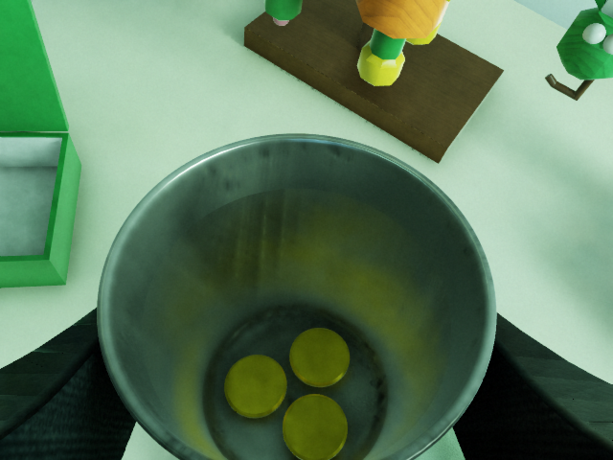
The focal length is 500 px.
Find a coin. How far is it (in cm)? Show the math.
Position in the image: (307, 423)
Endpoints: (282, 426), (347, 426)
Size in the image = 347 − 282 = 65 px
Real size ≈ 2.0 cm
Depth = focal length × real size ÷ size in the image = 500 × 2.0 ÷ 65 = 15.4 cm
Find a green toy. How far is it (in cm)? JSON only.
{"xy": [594, 57], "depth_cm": 27.1}
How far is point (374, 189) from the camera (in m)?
0.125
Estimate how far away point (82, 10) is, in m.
0.376
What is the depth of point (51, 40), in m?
0.356
